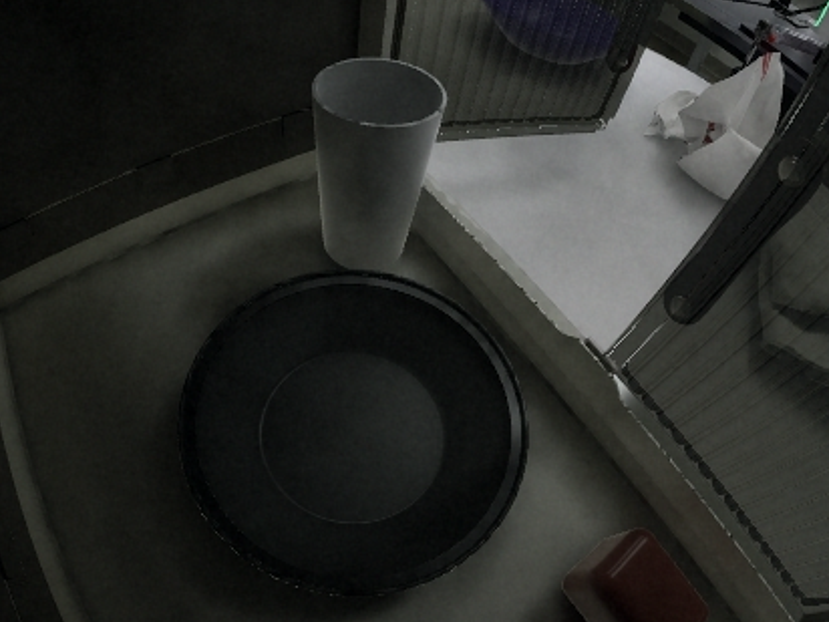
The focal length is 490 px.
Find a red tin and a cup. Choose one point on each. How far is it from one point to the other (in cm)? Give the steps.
Red tin: pixel (620, 608), depth ~ 15.9 cm
Cup: pixel (379, 111), depth ~ 27.0 cm
Difference in the image plane ~ 25.6 cm
Depth difference = 27.0 - 15.9 = 11.1 cm
Total distance = sqrt(difference in the image plane**2 + depth difference**2) = sqrt(25.6**2 + 11.1**2) = 27.9 cm
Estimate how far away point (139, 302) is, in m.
0.272
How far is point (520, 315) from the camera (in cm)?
26.2
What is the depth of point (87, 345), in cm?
25.1
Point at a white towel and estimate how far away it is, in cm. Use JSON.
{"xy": [735, 101], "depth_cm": 33.4}
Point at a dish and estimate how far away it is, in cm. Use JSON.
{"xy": [302, 478], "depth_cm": 22.1}
